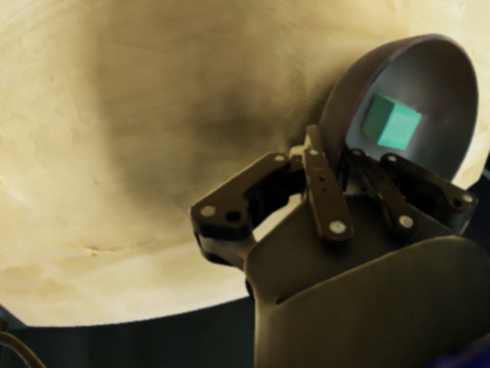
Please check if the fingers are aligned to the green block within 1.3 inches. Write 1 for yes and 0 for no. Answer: 0
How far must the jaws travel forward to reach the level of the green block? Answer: Around 0.6 inches to go.
